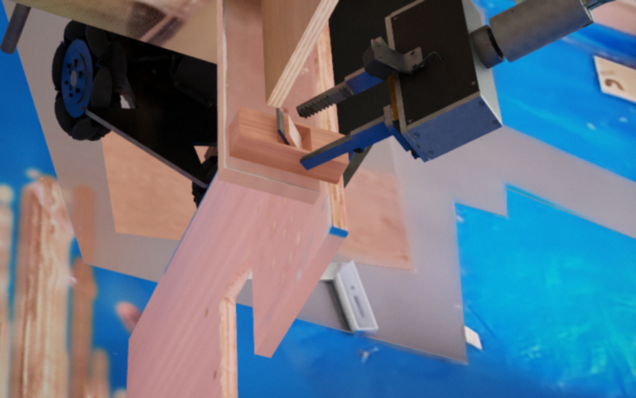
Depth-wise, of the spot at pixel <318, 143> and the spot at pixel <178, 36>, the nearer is the spot at pixel <318, 143>.
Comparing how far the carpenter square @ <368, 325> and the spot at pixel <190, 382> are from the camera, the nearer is the spot at pixel <190, 382>.
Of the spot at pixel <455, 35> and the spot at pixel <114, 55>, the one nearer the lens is the spot at pixel <455, 35>.
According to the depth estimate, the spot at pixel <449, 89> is 1.34 meters from the camera.
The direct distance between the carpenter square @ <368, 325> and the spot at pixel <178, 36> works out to 0.69 meters.
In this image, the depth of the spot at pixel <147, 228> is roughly 2.20 meters.
